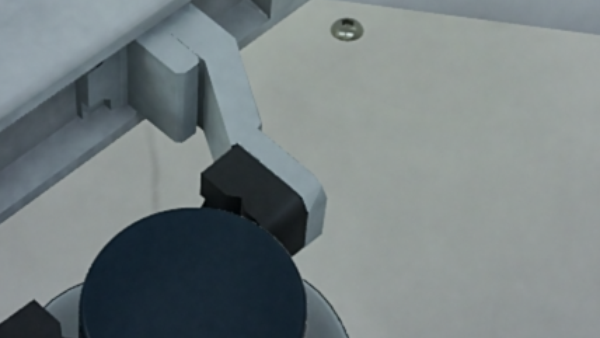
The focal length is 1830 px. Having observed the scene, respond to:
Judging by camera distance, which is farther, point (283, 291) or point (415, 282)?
point (415, 282)

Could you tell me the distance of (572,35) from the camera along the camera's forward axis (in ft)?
2.412

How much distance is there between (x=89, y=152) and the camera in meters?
0.349

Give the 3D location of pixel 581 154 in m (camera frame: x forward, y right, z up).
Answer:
(0.678, 0.105, 0.005)

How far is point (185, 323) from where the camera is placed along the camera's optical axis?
302 mm

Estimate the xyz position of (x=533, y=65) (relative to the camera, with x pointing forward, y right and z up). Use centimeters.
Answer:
(71.9, 9.2, 4.1)

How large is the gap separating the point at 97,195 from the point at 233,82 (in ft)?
1.071

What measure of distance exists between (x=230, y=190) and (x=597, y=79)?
41.6 centimetres

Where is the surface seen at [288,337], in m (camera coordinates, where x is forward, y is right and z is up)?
(0.302, -0.002, -0.028)

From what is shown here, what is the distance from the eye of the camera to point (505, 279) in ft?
2.056

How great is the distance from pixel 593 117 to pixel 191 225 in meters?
0.407

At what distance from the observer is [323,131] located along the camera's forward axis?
2.245 feet

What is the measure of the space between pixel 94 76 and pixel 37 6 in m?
0.019

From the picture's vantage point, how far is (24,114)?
1.061 ft

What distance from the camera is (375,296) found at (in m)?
0.618

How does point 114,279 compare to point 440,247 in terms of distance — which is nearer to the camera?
point 114,279

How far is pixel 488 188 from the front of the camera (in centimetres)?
66.2

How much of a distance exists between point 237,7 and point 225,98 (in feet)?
0.151

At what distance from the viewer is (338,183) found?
662 millimetres

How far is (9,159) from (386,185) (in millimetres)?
329

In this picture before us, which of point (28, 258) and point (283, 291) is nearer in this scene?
point (283, 291)
